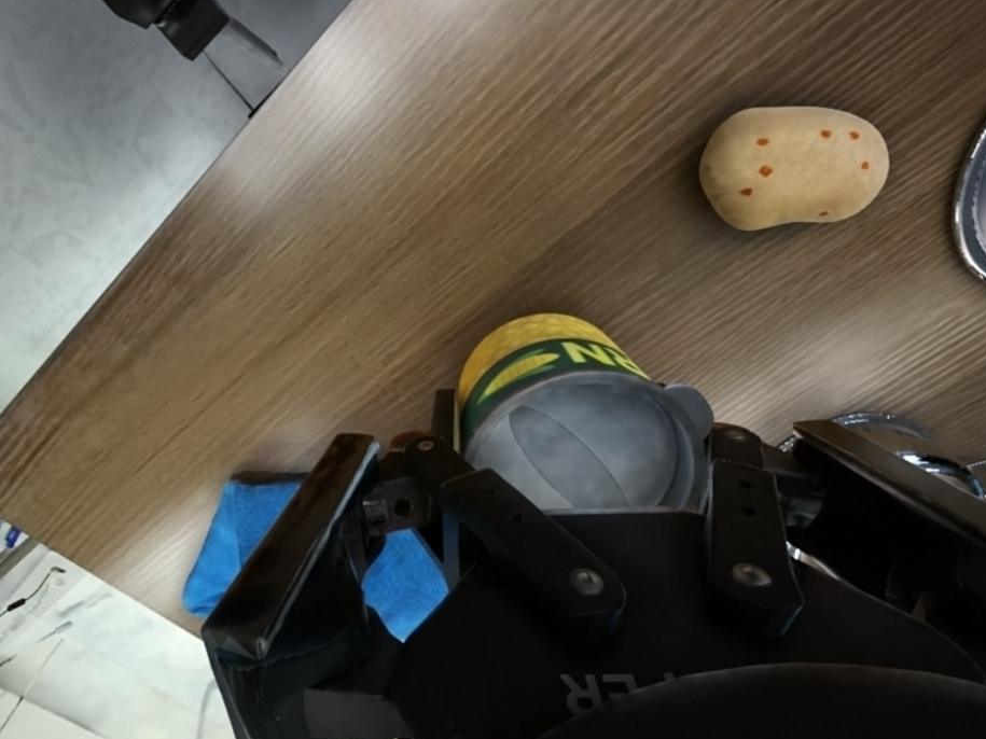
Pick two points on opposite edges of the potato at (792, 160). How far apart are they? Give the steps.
True size ≈ 3.7 cm
Endpoints: (787, 106), (799, 221)
Size in pixels = √((799 − 787)² + (221 − 106)²) = 116 px
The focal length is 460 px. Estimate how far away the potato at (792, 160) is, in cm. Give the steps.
Depth = focal length × true size ÷ size in pixels = 460 × 3.7 ÷ 116 = 14.7 cm
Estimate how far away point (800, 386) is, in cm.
20.7
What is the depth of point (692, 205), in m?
0.175
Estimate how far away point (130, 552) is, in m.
0.244
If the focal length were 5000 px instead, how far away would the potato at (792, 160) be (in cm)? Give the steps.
Depth = focal length × true size ÷ size in pixels = 5000 × 3.7 ÷ 116 = 159.5 cm
